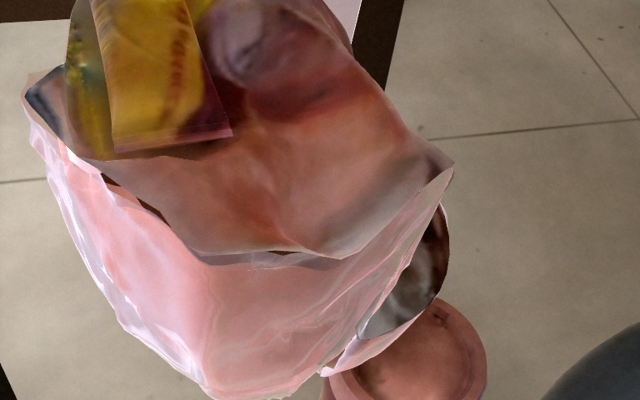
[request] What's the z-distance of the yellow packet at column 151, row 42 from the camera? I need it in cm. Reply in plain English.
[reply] The picture puts the yellow packet at column 151, row 42 at a depth of 23.5 cm.
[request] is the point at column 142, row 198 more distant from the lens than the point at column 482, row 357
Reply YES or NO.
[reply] NO
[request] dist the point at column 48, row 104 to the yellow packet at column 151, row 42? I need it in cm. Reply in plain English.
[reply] The real-world distance between the point at column 48, row 104 and the yellow packet at column 151, row 42 is approximately 4.0 cm.
